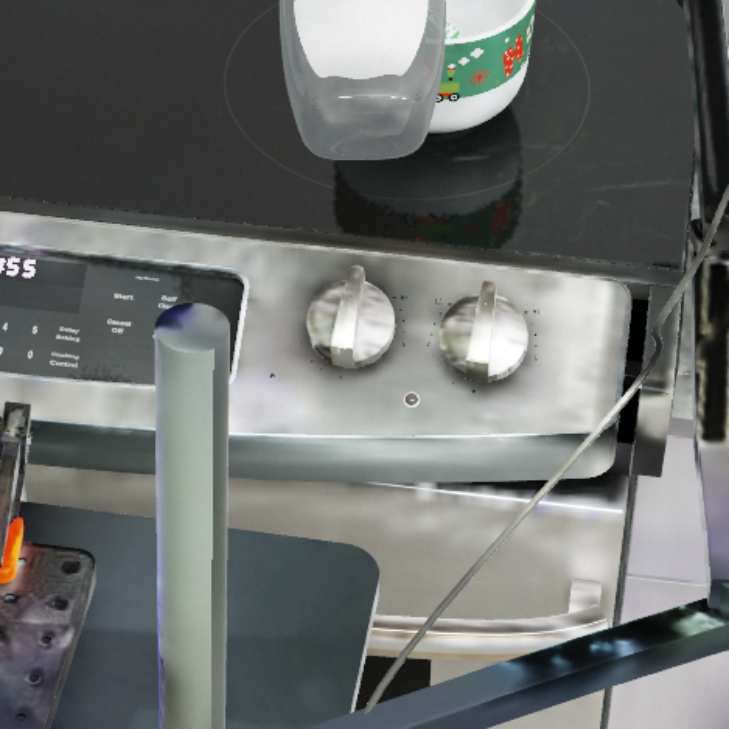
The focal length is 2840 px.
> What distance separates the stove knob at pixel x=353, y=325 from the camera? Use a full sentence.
The camera sees the stove knob at pixel x=353, y=325 at a depth of 1.62 m.
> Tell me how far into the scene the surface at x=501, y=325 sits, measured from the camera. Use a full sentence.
Seen from the camera, the surface at x=501, y=325 lies at a depth of 1.63 m.
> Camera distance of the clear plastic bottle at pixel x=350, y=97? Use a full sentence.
By my estimate, the clear plastic bottle at pixel x=350, y=97 is 1.48 m from the camera.
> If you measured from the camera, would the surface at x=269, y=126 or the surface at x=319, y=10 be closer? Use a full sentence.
In the comparison between the surface at x=269, y=126 and the surface at x=319, y=10, the closer to the camera is the surface at x=319, y=10.
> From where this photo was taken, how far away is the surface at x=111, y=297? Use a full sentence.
The range from the camera to the surface at x=111, y=297 is 1.68 m.
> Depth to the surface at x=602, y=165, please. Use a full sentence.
The surface at x=602, y=165 appears at a camera distance of 1.74 m.
